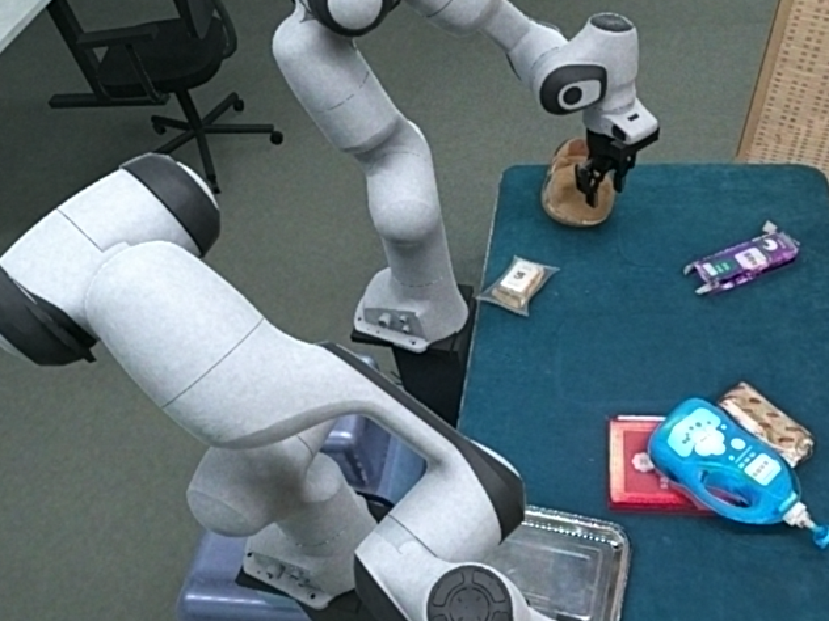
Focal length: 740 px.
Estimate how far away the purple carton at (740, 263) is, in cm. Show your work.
Physical size: about 20.5 cm
Edge pixels: (700, 286), (790, 236)
Size in pixels = sqrt((790 - 700)^2 + (286 - 236)^2) = 103 px
Distance = focal length * physical size / size in pixels = 740 * 20.5 / 103 = 147.3 cm
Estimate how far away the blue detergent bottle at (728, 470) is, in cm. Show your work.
Physical size: about 21.8 cm
Edge pixels: (662, 422), (786, 512)
Size in pixels = sqrt((786 - 662)^2 + (512 - 422)^2) = 153 px
Distance = focal length * physical size / size in pixels = 740 * 21.8 / 153 = 105.4 cm
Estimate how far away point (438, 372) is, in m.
1.489
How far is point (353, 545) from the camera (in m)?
1.075
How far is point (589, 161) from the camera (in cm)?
131.4
